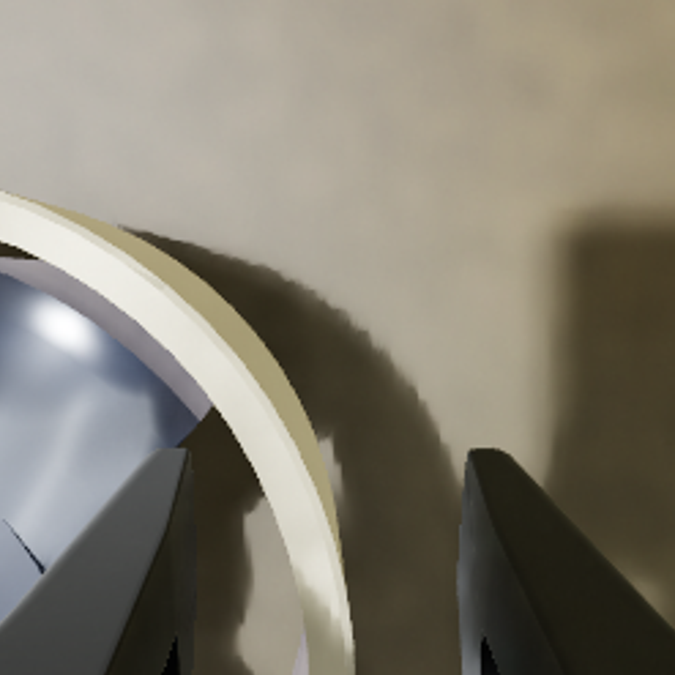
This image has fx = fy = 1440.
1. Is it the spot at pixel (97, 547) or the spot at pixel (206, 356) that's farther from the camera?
the spot at pixel (206, 356)
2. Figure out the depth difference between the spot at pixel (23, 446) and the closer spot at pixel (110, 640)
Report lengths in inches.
1.8 inches
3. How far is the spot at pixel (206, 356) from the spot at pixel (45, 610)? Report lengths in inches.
1.4 inches
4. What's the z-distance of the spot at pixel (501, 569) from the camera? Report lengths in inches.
3.7 inches
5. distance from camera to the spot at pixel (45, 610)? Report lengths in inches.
3.2 inches
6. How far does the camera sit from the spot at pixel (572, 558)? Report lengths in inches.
3.6 inches
